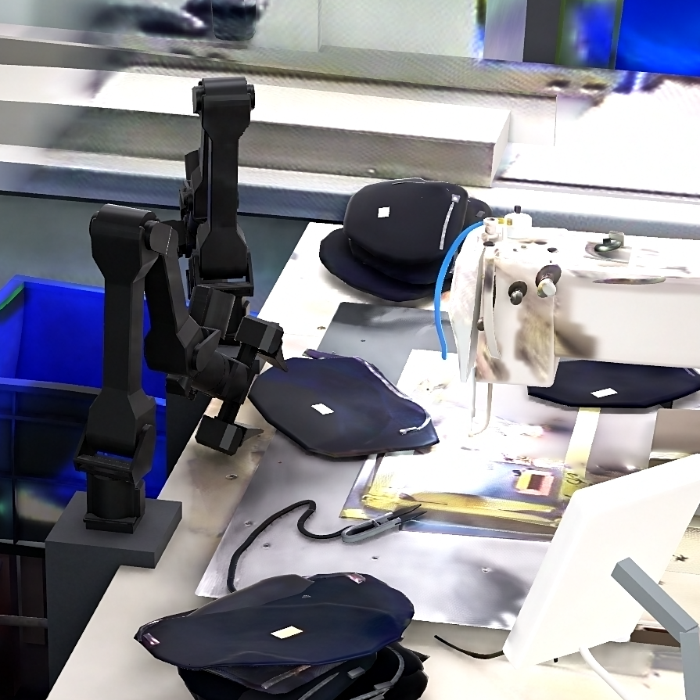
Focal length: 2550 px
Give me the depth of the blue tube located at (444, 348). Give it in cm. 332
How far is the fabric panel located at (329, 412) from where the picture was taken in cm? 348
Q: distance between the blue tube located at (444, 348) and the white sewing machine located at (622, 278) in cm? 26
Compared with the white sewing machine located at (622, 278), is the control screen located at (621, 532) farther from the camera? No.
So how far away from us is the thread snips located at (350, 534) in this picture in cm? 317
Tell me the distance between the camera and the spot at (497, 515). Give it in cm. 324
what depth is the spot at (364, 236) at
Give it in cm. 399
